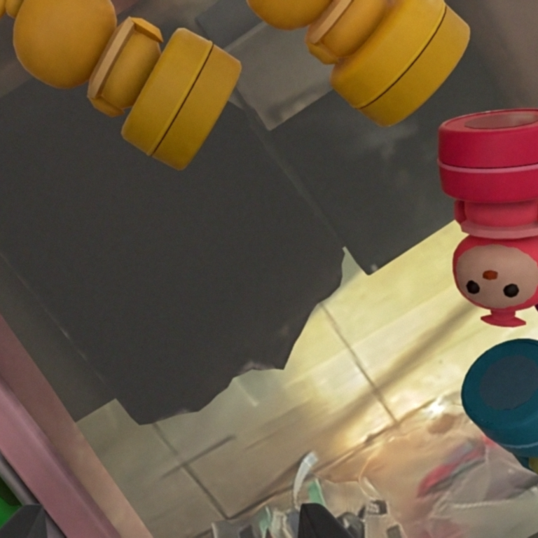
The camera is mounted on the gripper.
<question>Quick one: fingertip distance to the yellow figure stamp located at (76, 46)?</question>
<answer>7.9 cm</answer>
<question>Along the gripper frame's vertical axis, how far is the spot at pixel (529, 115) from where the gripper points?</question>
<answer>5.2 cm up</answer>
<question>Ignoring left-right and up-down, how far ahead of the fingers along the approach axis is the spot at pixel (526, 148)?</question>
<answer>3.9 cm</answer>
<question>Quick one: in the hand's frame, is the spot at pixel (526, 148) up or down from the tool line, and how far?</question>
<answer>4.9 cm up</answer>
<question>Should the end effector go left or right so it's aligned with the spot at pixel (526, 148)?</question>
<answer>right</answer>
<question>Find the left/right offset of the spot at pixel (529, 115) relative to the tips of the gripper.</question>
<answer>6.6 cm to the right</answer>
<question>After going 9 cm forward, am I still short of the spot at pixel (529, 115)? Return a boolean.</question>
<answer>false</answer>
